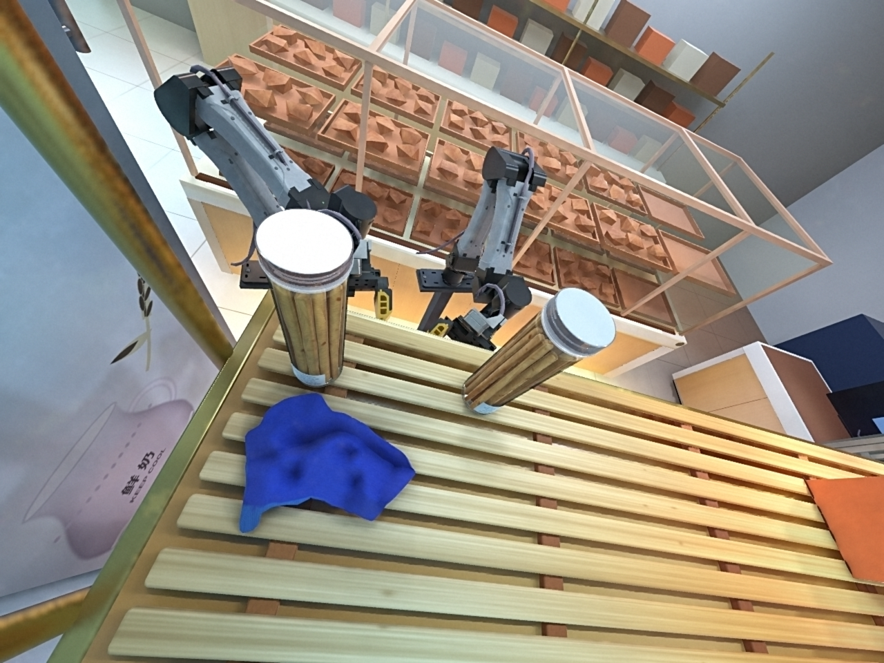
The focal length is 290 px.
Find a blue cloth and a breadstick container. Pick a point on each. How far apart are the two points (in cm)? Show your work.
Blue cloth: pixel (310, 461), depth ≈ 26.6 cm
Breadstick container: pixel (504, 371), depth ≈ 28.6 cm
Offset in the image plane ≈ 19.9 cm
Depth offset = 28.6 − 26.6 = 2.0 cm
Distance = √(offset in the image plane² + depth offset²) = √(19.9² + 2.0²) = 20.0 cm
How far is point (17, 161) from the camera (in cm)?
32.0
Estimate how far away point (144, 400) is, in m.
0.616
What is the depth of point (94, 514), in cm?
57.0
